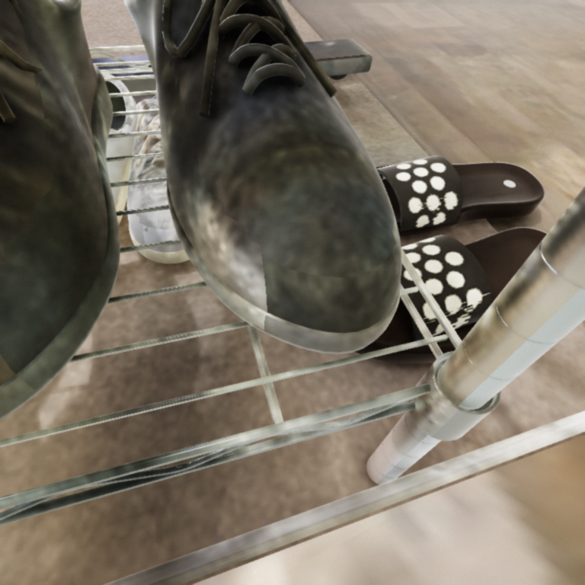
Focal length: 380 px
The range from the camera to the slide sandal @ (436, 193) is four hundred twelve millimetres.
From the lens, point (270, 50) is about one hundred forty-eight millimetres away.
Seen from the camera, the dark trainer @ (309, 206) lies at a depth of one hundred thirty-nine millimetres.
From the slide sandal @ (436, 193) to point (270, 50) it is three hundred thirteen millimetres.
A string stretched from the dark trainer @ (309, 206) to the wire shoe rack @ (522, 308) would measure seventy-seven millimetres.
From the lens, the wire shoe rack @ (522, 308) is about one hundred eleven millimetres away.
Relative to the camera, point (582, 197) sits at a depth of ninety millimetres.
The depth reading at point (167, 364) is three hundred twenty-one millimetres.
